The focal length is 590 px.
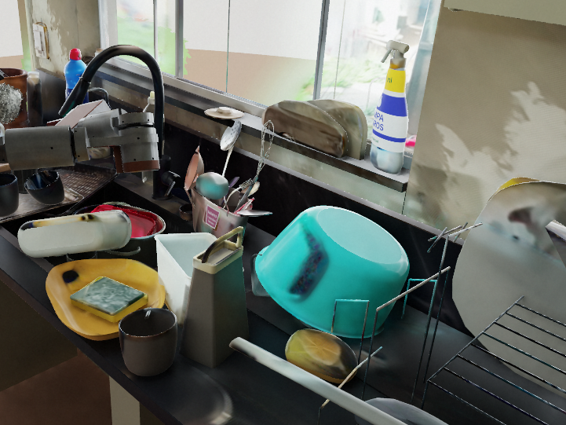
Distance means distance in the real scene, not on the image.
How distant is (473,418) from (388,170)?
495 millimetres

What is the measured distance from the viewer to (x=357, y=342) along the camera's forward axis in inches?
42.10

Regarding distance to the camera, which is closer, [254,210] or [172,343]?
[172,343]

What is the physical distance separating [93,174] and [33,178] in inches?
7.03

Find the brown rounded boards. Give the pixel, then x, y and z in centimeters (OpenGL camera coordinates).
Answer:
(299,121), at (3.6, 20.0, -130.7)

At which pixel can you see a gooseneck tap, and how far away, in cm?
[76, 100], 135.3 cm

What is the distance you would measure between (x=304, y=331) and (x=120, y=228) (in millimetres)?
491

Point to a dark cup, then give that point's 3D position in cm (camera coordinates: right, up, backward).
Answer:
(42, 185), at (-60.6, 6.9, -150.7)

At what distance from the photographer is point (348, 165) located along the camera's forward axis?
1234mm

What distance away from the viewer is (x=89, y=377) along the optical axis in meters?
2.389

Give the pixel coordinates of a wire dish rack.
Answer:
(481,396)

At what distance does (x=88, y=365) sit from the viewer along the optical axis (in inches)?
96.54

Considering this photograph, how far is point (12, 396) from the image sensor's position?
226.5cm

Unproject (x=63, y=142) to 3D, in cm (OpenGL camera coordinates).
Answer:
(-37.9, 12.0, -102.9)

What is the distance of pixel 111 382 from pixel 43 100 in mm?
1272

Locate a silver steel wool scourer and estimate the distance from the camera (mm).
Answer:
[9, 103], 1249 mm

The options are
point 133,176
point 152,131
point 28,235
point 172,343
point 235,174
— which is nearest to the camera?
point 172,343

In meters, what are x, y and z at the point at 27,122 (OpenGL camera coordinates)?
(-0.830, 0.291, -1.944)

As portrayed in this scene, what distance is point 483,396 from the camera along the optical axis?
3.156 feet

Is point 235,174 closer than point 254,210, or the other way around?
point 254,210

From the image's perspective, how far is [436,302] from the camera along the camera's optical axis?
45.27 inches

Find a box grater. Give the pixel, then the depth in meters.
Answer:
(210, 316), 0.947 meters

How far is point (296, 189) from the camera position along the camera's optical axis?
4.385 feet
